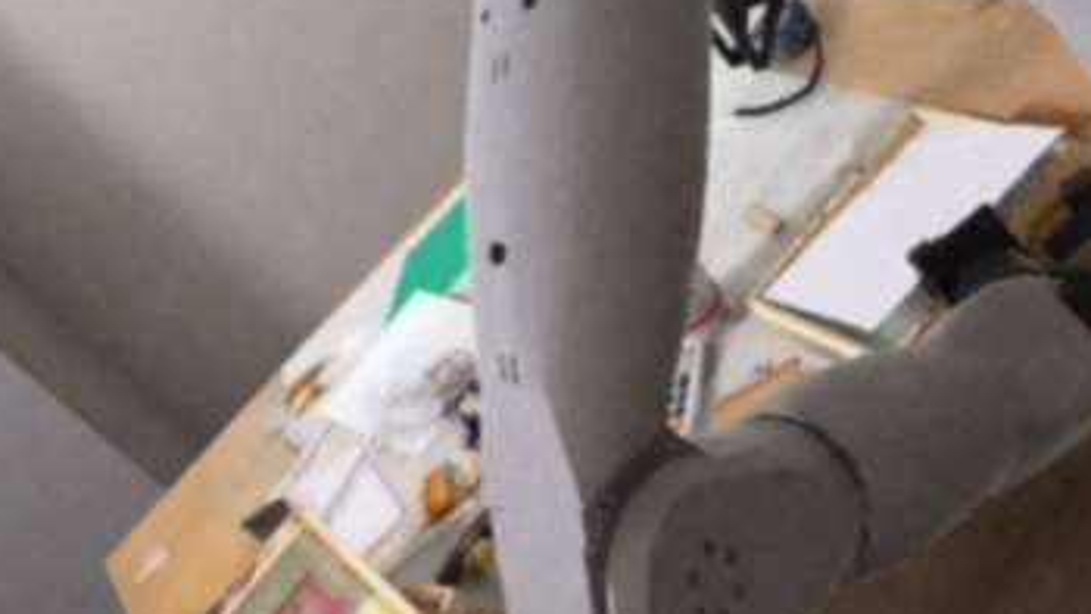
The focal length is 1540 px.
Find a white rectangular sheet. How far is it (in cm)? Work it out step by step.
Pixel: (964, 157)
Edge pixels: (817, 314), (1000, 124)
Size in the image = sqrt((1000 - 817)**2 + (314 - 124)**2) = 264 px
Actual size ~ 22.2 cm
Depth = focal length * actual size / size in the image = 1540 * 22.2 / 264 = 129.5 cm
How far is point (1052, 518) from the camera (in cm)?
209.8
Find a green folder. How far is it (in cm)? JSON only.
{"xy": [444, 263], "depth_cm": 180.5}
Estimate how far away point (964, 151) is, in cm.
127.2
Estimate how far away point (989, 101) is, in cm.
133.1
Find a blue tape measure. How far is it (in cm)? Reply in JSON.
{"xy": [796, 20], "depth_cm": 157.5}
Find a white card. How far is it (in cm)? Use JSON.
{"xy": [363, 518], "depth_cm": 154.2}
